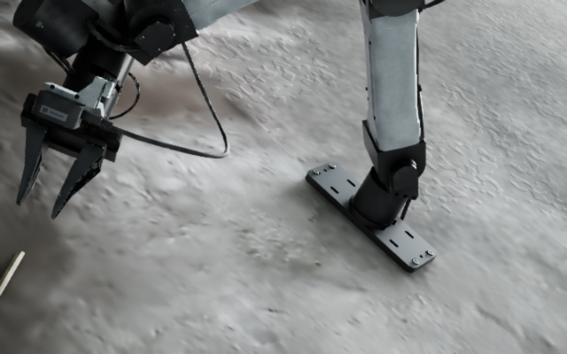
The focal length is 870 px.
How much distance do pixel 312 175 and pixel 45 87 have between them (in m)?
0.47

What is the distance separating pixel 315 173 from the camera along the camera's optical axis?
1.19 m

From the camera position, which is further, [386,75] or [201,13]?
[386,75]

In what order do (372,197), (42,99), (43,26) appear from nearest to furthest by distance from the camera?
(42,99)
(43,26)
(372,197)

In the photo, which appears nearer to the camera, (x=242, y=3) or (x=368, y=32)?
(x=242, y=3)

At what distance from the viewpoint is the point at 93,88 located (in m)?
0.81

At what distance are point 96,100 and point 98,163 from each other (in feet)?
0.33

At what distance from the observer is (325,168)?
3.990ft

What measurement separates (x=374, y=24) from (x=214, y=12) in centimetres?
17.5

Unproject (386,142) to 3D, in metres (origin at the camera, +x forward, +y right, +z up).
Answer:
(1.056, 0.125, 0.041)

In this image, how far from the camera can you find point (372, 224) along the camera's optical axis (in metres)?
1.15

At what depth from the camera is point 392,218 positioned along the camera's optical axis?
1154 mm

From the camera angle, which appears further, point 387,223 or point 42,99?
point 387,223

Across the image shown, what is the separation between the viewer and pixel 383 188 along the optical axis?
1123 millimetres

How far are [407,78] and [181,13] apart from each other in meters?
0.28

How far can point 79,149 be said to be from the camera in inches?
35.77

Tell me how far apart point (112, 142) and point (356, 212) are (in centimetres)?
37.8

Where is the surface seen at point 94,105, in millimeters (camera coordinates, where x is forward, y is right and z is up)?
(815, -177, 67)

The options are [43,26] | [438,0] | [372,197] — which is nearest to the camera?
[43,26]

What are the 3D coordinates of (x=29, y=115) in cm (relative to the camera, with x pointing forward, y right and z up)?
(90.5, -26.3, 6.4)

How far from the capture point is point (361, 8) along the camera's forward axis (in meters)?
0.98

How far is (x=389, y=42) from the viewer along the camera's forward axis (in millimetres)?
964
